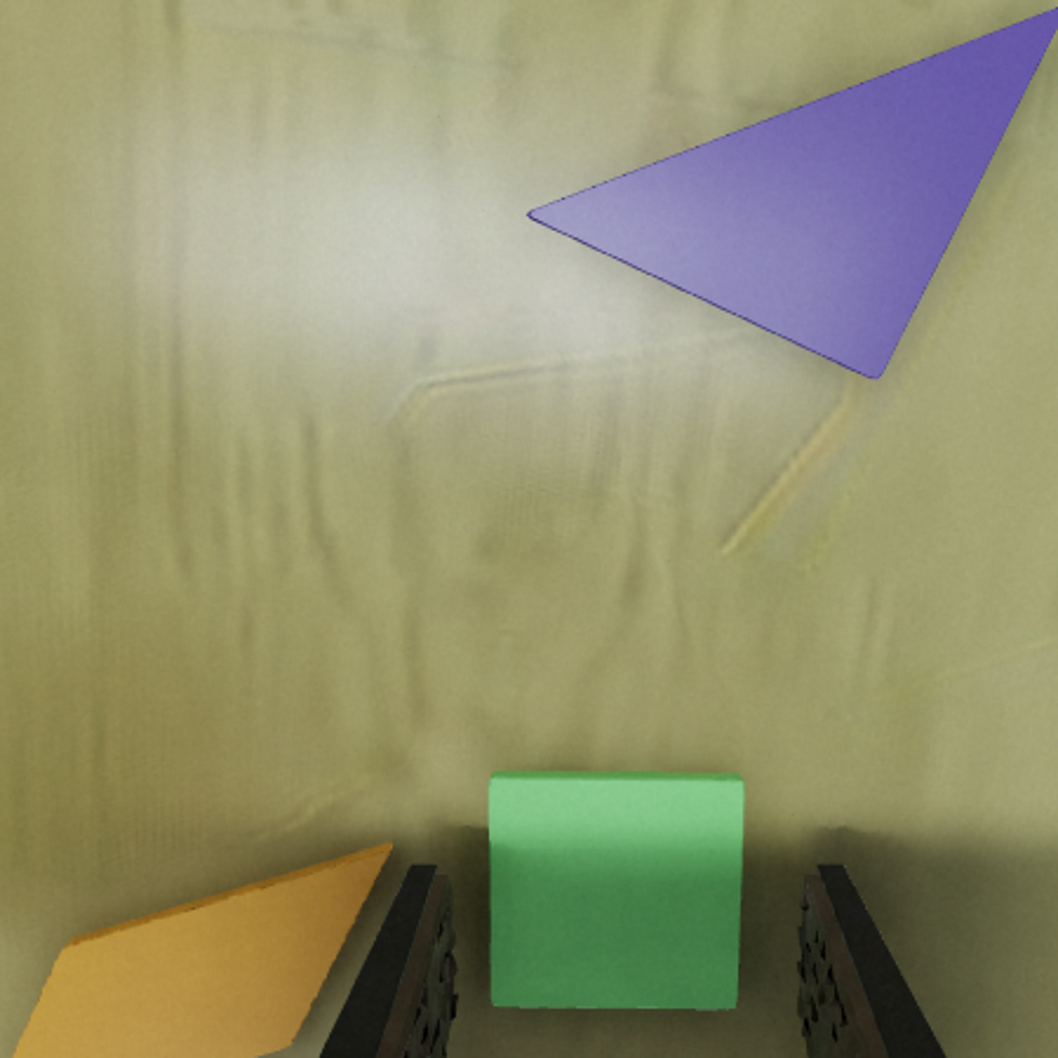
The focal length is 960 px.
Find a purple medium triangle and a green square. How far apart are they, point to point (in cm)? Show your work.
Purple medium triangle: pixel (847, 210), depth ~ 14.1 cm
Green square: pixel (603, 845), depth ~ 15.9 cm
Gap in the image plane ~ 10.6 cm
Depth gap = 15.9 - 14.1 = 1.8 cm
Total distance = sqrt(gap in the image plane**2 + depth gap**2) = sqrt(10.6**2 + 1.8**2) = 10.8 cm
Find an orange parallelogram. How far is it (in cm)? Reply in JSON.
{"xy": [172, 1000], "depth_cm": 16.4}
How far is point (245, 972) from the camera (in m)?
0.163
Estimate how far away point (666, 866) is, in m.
0.159
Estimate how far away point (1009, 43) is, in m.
0.137
